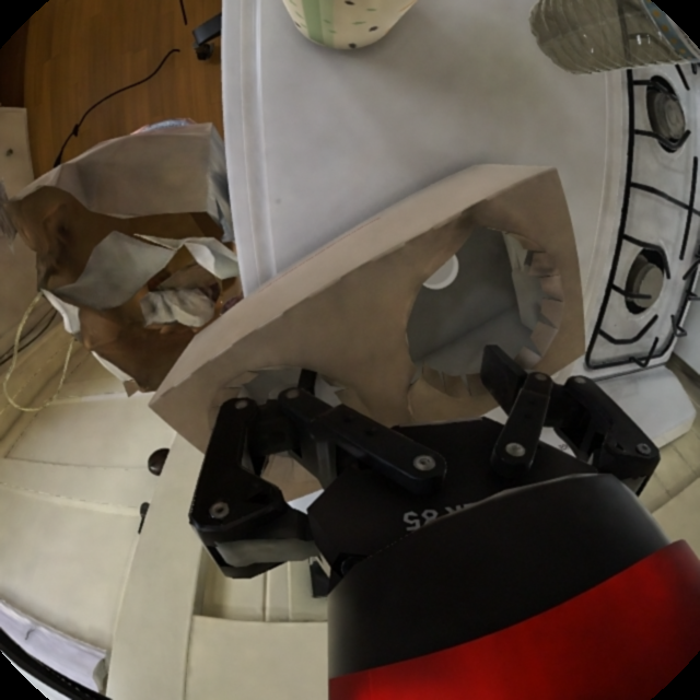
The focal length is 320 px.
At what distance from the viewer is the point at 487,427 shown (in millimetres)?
95

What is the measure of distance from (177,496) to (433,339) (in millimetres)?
335

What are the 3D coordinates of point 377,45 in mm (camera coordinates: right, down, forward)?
(16, -170, 119)

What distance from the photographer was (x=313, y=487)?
7.09 inches

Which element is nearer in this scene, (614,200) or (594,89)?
(594,89)

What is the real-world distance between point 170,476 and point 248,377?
307 millimetres

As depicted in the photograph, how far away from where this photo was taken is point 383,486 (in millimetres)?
75

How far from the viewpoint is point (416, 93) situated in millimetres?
137

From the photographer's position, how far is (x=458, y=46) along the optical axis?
0.390 ft

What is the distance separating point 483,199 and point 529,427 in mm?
80

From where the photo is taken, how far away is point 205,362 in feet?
0.416

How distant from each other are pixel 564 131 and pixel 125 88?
4.498 ft

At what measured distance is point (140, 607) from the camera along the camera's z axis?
0.188 m

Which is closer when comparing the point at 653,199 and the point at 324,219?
the point at 324,219

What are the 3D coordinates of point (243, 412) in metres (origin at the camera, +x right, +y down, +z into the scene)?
(-0.036, 0.021, 0.103)

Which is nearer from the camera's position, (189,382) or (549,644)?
(549,644)

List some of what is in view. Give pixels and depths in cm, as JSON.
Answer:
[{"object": "burner grate", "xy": [607, 336], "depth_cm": 27.8}, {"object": "paper", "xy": [123, 273], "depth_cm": 32.9}, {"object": "crumpled tissue", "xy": [179, 303], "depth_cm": 38.7}]

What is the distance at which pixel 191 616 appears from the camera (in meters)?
0.194
